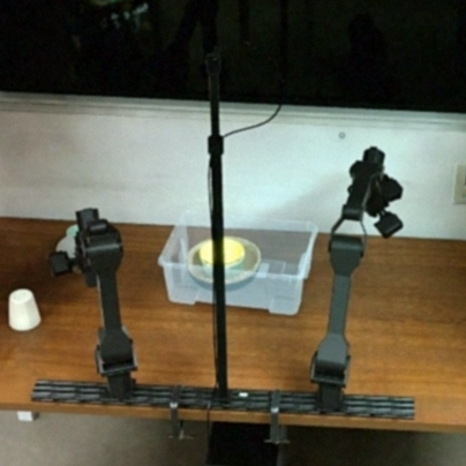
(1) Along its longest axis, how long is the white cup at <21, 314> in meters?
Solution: 0.10 meters
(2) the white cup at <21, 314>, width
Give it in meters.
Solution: 0.07 meters
